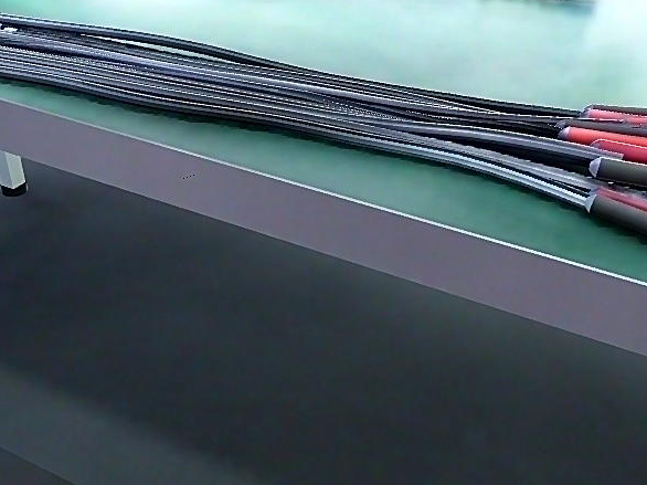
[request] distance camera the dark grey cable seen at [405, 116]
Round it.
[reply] 0.29 m
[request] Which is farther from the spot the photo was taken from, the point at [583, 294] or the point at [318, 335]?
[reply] The point at [318, 335]
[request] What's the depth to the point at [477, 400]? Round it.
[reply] 1.19 m
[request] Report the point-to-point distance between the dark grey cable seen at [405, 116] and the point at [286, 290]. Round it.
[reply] 1.13 m
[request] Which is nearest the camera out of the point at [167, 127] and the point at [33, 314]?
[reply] The point at [167, 127]
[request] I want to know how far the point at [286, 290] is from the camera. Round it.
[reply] 1.41 m
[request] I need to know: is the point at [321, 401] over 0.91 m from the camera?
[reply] Yes
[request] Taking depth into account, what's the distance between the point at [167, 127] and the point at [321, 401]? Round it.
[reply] 0.94 m
